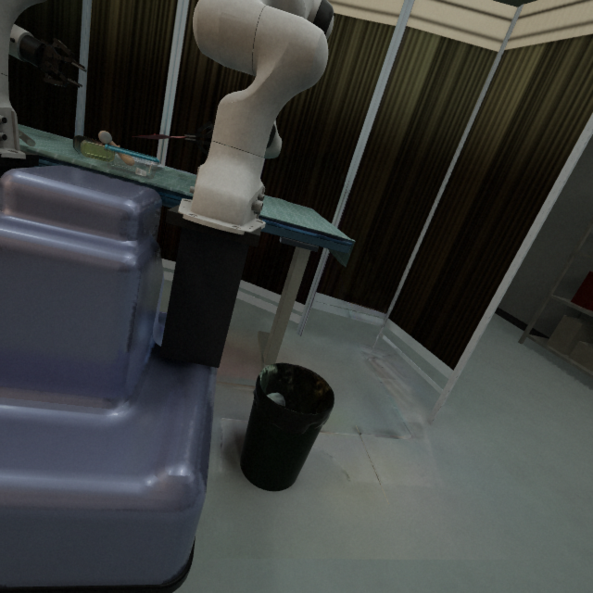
From the viewpoint of this shot, is the waste bin near (281, 459) under 200 cm away?
A. Yes
B. No

A

Identify the one closer to the camera: the point at (226, 266) or the clear plastic container near (143, 170).
A. the point at (226, 266)
B. the clear plastic container near (143, 170)

A

From the camera's point of view, which is nearer: the point at (70, 160) or the point at (416, 212)?
A. the point at (70, 160)
B. the point at (416, 212)

A

